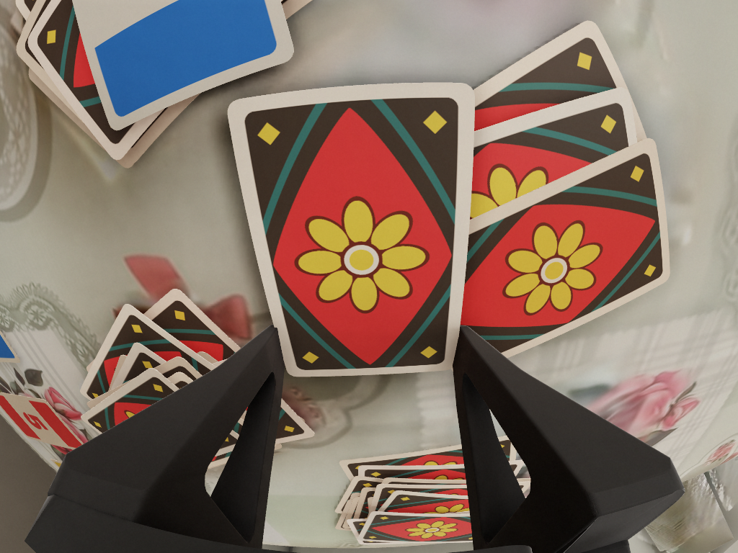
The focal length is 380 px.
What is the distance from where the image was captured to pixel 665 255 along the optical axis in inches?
3.96

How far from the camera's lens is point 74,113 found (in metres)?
0.079

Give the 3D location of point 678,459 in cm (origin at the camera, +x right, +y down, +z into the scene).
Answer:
(22.5, 13.3, 19.2)

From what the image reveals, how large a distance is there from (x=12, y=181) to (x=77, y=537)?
13.0cm

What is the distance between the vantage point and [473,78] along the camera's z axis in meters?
0.082

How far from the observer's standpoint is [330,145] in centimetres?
8.0

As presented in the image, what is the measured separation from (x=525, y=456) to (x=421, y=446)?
0.110m

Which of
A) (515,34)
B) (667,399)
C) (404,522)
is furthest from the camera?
(404,522)

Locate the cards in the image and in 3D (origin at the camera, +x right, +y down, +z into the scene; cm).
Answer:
(377,499), at (0.4, 11.9, 18.2)

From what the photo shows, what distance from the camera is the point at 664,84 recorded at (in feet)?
0.252

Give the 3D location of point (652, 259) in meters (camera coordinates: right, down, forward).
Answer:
(0.093, -0.006, 0.101)

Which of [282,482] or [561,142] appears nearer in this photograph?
[561,142]

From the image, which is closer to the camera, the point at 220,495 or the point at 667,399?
the point at 220,495

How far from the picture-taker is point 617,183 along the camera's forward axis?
0.292 feet

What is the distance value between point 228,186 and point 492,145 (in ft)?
0.230

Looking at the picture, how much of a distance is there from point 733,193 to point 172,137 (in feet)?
0.607

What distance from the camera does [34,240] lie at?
4.23 inches

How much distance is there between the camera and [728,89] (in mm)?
73

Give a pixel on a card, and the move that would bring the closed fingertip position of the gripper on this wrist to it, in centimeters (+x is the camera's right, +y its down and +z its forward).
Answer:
(55, 430), offset (-20.9, 8.3, 6.4)
